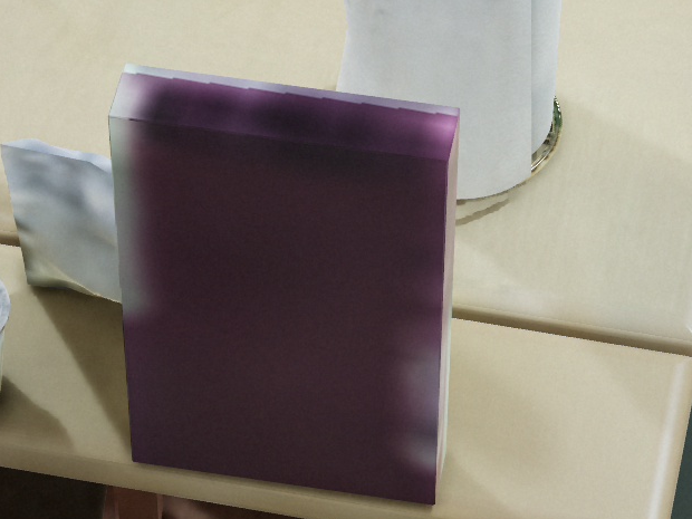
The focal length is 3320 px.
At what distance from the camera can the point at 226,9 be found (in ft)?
8.118

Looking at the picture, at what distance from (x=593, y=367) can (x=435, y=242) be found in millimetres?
302

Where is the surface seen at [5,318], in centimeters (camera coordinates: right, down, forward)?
(-22.2, 3.9, 216.5)

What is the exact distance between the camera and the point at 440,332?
80.15 inches

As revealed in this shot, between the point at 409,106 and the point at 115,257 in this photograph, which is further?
the point at 115,257

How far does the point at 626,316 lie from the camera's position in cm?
227.1

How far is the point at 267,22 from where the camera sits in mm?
2465

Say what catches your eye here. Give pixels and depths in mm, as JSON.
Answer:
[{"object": "purple box", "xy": [311, 284], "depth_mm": 2025}]

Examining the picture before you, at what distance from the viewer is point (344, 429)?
212.1 cm

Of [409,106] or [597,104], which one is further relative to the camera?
[597,104]

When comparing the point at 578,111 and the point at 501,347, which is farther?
the point at 578,111

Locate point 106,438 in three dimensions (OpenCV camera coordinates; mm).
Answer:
(-159, 118, 2201)

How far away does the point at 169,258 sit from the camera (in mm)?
2031

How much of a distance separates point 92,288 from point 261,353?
0.648 feet

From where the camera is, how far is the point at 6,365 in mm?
2243

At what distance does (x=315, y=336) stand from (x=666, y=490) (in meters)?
0.278

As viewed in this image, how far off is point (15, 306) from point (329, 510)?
0.272 metres

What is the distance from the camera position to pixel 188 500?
3133mm
